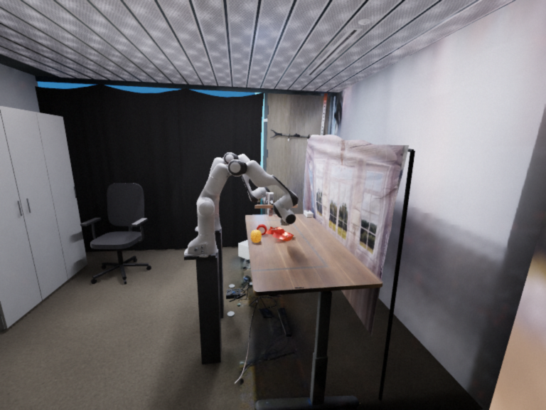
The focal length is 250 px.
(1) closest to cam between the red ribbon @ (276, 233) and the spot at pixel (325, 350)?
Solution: spot at pixel (325, 350)
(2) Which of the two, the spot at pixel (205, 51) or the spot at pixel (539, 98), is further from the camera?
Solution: spot at pixel (205, 51)
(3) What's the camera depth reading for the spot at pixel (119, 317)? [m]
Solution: 2.34
